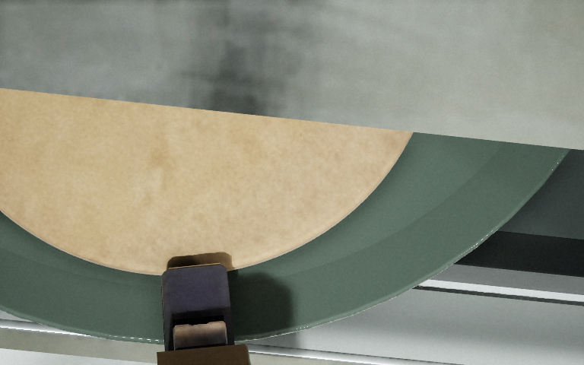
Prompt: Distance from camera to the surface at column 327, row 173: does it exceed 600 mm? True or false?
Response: False.

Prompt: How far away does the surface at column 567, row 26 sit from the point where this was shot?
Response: The range from the camera to the surface at column 567, row 26 is 165 mm.

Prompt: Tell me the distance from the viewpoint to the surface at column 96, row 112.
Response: The surface at column 96, row 112 is at a depth of 488 mm.

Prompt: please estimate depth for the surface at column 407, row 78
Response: Looking through the camera, the surface at column 407, row 78 is about 190 mm away.

